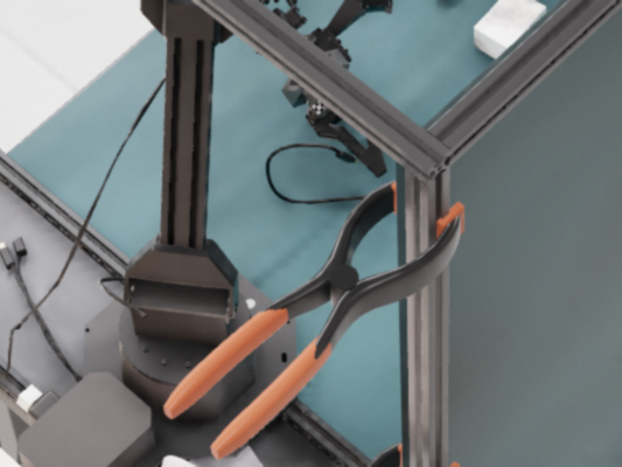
camera range to pixel (x=588, y=169): 2.08 m
pixel (x=97, y=332) camera depth: 2.84 m
estimated 3D distance, pixel (x=90, y=291) to pixel (x=279, y=162): 0.23 m
camera range to pixel (x=90, y=291): 2.91 m
est. distance pixel (x=330, y=37) to pixel (x=588, y=169): 0.86 m
pixel (x=346, y=424) camera range: 2.82 m
range to pixel (x=330, y=37): 2.91 m
